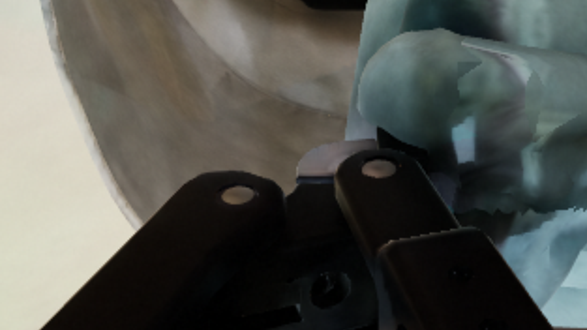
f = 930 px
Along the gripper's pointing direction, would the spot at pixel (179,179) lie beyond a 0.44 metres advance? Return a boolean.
False
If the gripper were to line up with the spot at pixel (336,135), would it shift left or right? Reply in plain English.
Left!
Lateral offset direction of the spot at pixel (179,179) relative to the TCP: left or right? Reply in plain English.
Left, no doubt.
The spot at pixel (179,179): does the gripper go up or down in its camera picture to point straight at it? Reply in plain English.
Down, in the image.
